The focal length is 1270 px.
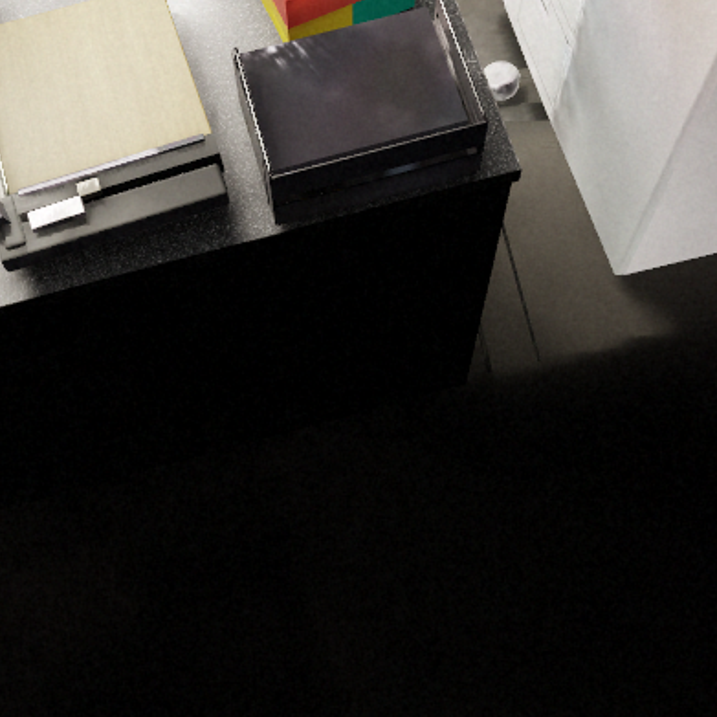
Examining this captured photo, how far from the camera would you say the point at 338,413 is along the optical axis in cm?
243.5

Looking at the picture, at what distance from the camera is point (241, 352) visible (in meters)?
2.005

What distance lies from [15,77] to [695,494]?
1.459 metres

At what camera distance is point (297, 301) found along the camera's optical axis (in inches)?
74.00

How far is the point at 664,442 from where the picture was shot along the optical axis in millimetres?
2446

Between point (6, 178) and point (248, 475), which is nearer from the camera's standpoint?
point (6, 178)

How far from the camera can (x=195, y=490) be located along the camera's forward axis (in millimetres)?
2415

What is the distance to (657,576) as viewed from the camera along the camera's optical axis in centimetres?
235.9

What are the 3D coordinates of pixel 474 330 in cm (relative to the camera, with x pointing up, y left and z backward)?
(4.8, -20.0, -221.9)

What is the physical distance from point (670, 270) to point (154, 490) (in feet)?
3.639

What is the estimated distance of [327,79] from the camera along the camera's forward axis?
161.9 cm

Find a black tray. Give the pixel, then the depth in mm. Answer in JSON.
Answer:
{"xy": [299, 198], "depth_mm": 1660}

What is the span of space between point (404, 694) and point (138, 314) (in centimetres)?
92.5

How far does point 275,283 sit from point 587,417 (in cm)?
89.5

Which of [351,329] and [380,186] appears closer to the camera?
[380,186]

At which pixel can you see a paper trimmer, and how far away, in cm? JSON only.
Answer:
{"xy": [66, 162], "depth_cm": 162.6}

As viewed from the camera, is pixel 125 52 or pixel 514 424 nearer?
pixel 125 52

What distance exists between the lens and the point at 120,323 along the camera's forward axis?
177.2cm

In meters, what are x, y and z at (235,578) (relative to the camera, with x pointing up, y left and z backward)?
(-0.406, 0.228, -2.357)
